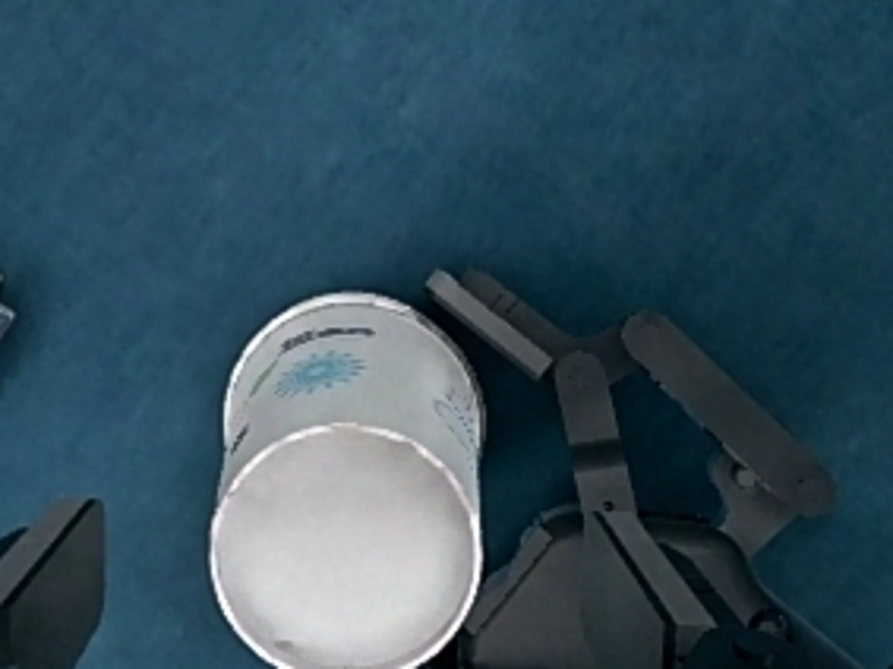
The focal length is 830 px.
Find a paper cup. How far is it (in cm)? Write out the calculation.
Position in the image: (323, 503)
Edges: (221, 485), (479, 496)
Size in pixels = sqrt((479 - 221)**2 + (496 - 485)**2) = 258 px
True size ~ 4.7 cm
Depth = focal length * true size / size in pixels = 830 * 4.7 / 258 = 15.1 cm
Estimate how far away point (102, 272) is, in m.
0.24
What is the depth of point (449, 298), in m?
0.21
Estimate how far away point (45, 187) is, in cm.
23.6
